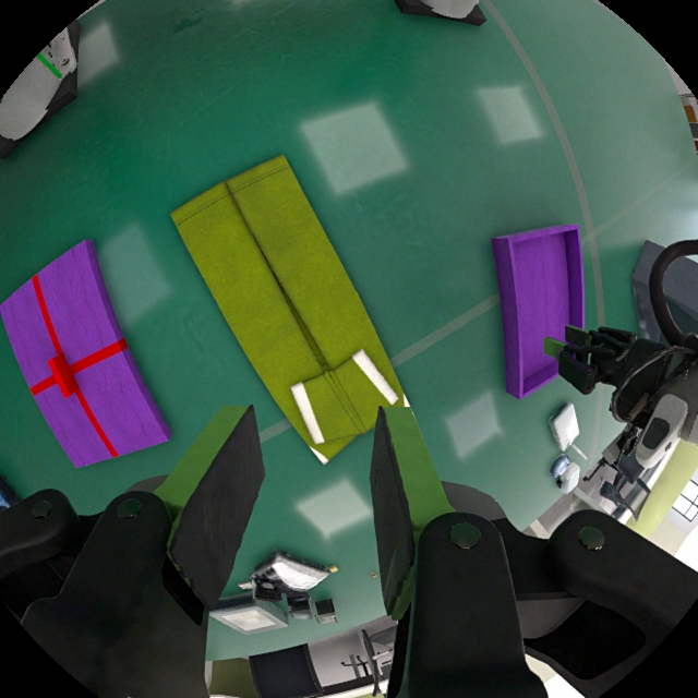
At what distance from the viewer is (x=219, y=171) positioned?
0.930 feet

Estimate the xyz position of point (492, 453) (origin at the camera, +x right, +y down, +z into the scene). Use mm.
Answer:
(296, 215, 535)

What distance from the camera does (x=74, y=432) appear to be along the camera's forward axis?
0.297 meters

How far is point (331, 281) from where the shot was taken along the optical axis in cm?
34.9

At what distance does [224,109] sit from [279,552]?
0.716 metres

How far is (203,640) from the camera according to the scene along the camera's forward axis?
1.10 inches

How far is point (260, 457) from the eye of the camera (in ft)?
0.246

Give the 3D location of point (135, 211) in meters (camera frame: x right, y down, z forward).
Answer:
(-0.261, -0.169, 0.268)

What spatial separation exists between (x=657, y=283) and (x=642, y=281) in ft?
1.806

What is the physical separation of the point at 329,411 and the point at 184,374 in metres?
0.201

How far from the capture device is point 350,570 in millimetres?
551

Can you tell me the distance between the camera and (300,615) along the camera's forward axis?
49.4 centimetres

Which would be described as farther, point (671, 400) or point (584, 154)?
point (584, 154)

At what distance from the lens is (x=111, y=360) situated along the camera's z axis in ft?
0.957

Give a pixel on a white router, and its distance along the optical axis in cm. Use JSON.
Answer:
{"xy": [564, 430], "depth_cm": 56.2}

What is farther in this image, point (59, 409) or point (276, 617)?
point (276, 617)

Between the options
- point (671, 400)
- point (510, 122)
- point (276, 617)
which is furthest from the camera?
point (276, 617)

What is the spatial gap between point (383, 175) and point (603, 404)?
87.6cm

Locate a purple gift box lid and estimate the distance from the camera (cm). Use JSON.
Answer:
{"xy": [87, 394], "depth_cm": 29.1}
